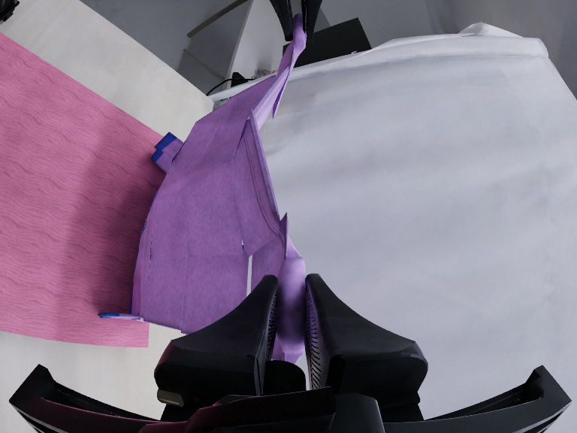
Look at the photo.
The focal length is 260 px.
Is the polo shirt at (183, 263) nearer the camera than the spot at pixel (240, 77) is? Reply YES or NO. YES
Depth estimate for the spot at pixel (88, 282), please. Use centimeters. 32.5 cm
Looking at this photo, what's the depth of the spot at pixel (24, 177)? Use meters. 0.246 m
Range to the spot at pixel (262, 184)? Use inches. 6.0 in
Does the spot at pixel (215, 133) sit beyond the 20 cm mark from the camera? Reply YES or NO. YES
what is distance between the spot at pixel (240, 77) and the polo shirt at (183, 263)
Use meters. 0.950 m
